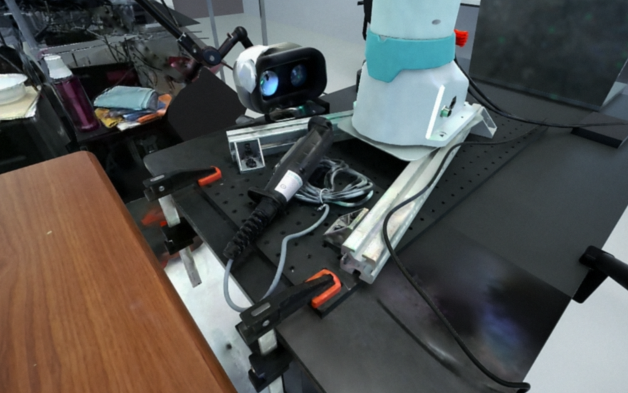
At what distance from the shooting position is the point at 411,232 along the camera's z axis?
390mm

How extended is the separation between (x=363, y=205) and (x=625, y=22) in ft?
2.03

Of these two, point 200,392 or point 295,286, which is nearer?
point 200,392

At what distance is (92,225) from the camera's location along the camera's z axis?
36.7 centimetres

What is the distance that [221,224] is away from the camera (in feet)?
1.38

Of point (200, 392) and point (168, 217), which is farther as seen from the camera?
point (168, 217)

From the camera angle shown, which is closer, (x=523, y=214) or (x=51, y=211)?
(x=51, y=211)

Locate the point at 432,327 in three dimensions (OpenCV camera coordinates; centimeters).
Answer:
(11.6, 12.9, 30.5)

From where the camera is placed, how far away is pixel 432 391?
262mm

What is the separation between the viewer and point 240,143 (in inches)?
19.43

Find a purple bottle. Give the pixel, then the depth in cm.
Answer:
(83,116), 114.8 cm

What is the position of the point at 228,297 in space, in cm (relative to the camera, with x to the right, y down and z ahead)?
(-8.9, 10.5, 32.2)

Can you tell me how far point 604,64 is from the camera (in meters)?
0.62

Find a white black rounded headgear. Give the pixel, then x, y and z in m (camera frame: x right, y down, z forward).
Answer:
(268, 81), at (-0.078, -0.196, 0.529)

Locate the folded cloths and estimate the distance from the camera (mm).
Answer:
[131,110], 1246 mm

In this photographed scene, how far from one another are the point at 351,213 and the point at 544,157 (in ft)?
1.33

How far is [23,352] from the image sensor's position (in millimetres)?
253

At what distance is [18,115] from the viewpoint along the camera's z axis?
1.07m

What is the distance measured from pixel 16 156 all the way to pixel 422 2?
1431mm

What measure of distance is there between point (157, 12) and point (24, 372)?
49.1 cm
